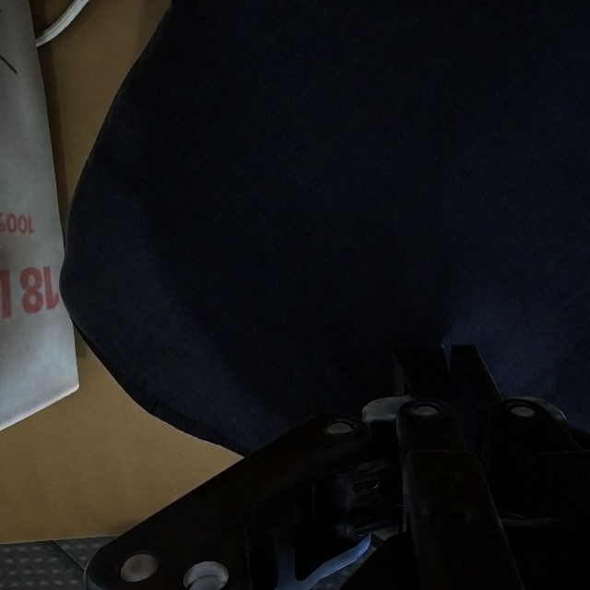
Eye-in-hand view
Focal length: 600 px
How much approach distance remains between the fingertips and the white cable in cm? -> 25 centimetres.
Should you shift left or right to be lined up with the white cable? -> Left.
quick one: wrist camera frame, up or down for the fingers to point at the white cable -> Up.
